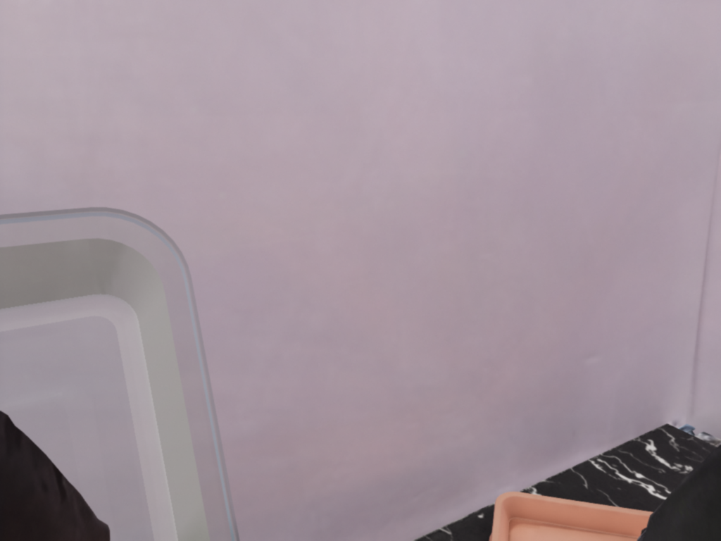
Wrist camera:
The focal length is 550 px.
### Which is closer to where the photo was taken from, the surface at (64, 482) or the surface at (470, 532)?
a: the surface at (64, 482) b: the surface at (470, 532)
a: the surface at (64, 482)

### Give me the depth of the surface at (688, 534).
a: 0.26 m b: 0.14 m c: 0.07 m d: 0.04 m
c: 0.07 m

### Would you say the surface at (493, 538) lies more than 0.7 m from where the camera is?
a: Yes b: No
b: No

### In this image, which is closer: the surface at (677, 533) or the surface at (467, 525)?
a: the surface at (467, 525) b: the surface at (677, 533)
b: the surface at (677, 533)

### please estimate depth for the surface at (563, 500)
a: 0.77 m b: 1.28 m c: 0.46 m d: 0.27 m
c: 0.46 m

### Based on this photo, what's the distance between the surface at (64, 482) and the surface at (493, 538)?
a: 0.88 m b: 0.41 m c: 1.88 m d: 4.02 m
b: 0.41 m

